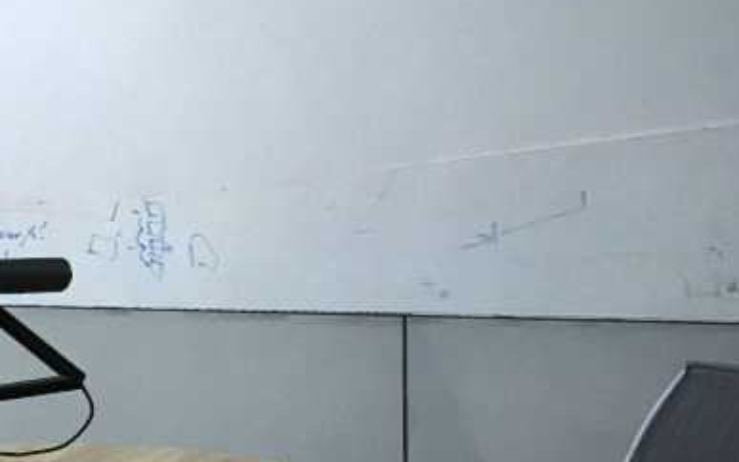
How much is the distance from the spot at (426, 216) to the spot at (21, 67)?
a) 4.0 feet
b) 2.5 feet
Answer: b) 2.5 feet
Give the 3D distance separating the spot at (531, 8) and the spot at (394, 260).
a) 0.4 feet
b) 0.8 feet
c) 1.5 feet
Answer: c) 1.5 feet
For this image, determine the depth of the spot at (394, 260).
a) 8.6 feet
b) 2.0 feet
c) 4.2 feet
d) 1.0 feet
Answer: a) 8.6 feet
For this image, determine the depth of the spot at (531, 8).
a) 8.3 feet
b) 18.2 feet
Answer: a) 8.3 feet
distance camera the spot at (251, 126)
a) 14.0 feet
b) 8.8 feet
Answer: b) 8.8 feet
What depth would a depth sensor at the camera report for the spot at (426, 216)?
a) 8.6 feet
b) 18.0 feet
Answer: a) 8.6 feet
